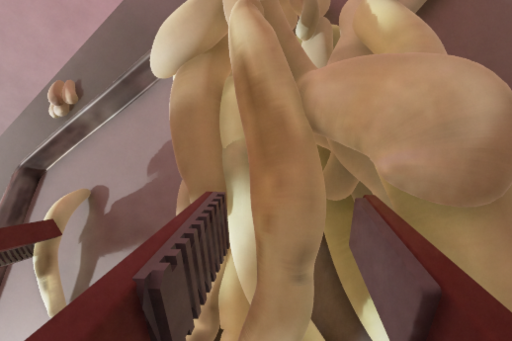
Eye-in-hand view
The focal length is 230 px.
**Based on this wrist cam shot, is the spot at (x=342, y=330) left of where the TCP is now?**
no

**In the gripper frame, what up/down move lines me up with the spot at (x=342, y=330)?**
down: 0.063 m

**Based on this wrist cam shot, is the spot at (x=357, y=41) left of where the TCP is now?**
no

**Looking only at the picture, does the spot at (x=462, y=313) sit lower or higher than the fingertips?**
lower

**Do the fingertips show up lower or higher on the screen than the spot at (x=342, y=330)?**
higher

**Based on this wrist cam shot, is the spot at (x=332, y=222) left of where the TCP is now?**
no

